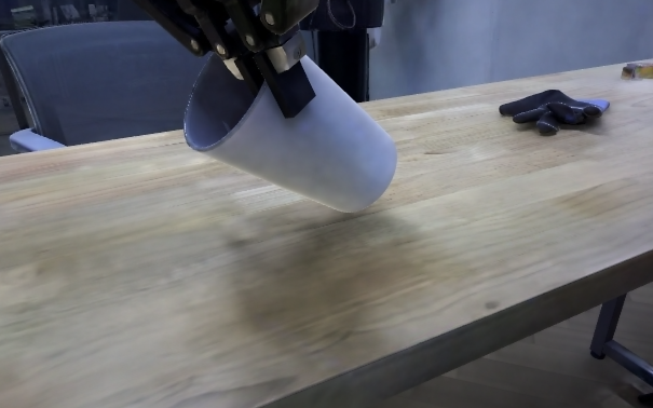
From the camera, how far is the black glove near (548, 117)?
Answer:
22.1 inches
Camera-wise, the tape roll near (648, 70) or the spot at pixel (499, 239), which is closer?
Answer:
the spot at pixel (499, 239)
For this photo, is the spot at pixel (43, 163) or the spot at pixel (226, 15) closer to the camera?
Answer:
the spot at pixel (226, 15)
Which is further into the scene, the spot at pixel (435, 212) or the spot at pixel (323, 256)?
Answer:
the spot at pixel (435, 212)
Let me know the depth of the spot at pixel (497, 253).
Answer:
11.7 inches
